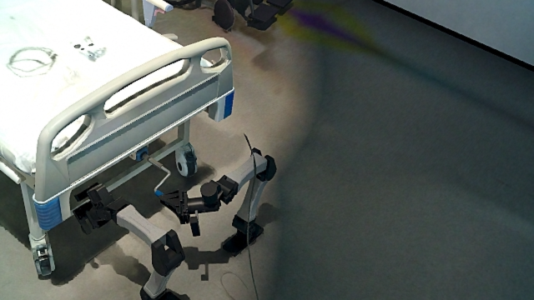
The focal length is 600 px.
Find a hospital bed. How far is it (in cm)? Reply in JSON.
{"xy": [153, 115], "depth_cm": 211.1}
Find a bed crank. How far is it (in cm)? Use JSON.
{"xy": [157, 187], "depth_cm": 216.1}
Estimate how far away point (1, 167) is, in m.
1.984
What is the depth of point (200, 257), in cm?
245.3
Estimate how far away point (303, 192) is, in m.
2.819
